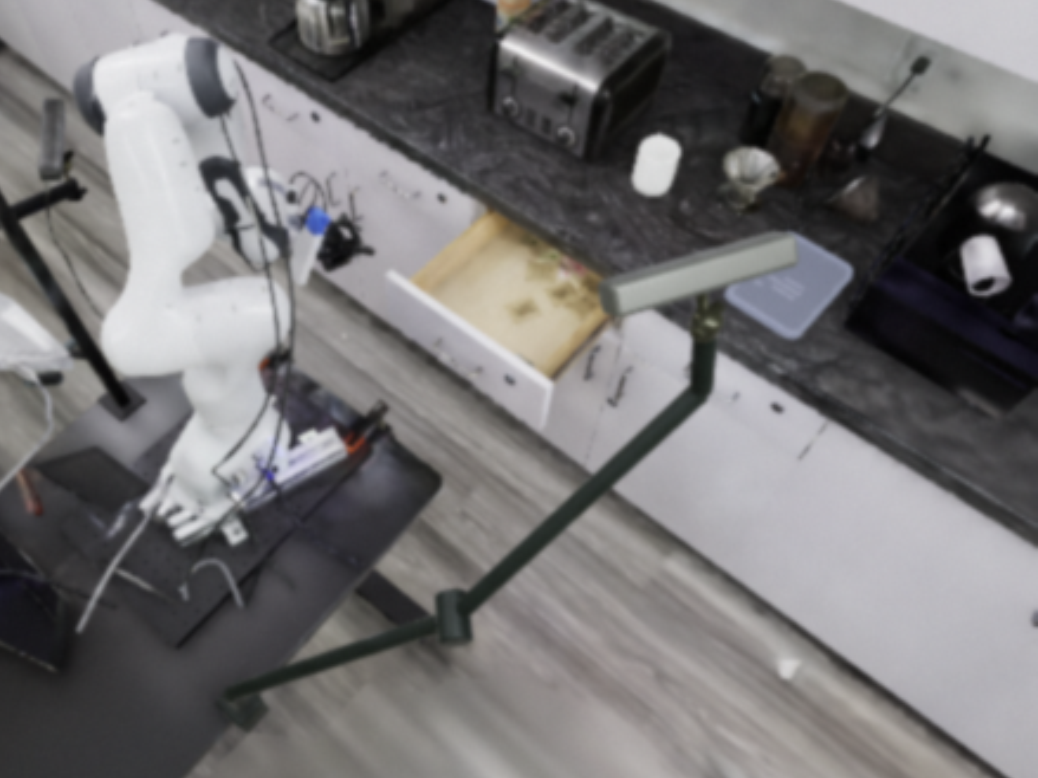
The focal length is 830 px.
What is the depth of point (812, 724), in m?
1.929
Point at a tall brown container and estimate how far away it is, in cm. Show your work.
Pixel: (807, 100)
Endpoints: (778, 117), (826, 141)
Apparent span = sqrt((826 - 778)^2 + (141 - 117)^2) = 54 px
Real span ≈ 9.9 cm
Depth = focal length * real span / apparent span = 830 * 9.9 / 54 = 152.2 cm
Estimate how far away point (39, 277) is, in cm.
122.4
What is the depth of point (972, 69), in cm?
149.6
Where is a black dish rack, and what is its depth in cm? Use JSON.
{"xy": [890, 322], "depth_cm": 137.7}
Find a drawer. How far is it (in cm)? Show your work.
Pixel: (448, 303)
Endpoints: (433, 257), (576, 361)
Apparent span = sqrt((576 - 433)^2 + (361 - 257)^2) = 177 px
Real span ≈ 35.2 cm
Depth = focal length * real span / apparent span = 830 * 35.2 / 177 = 165.1 cm
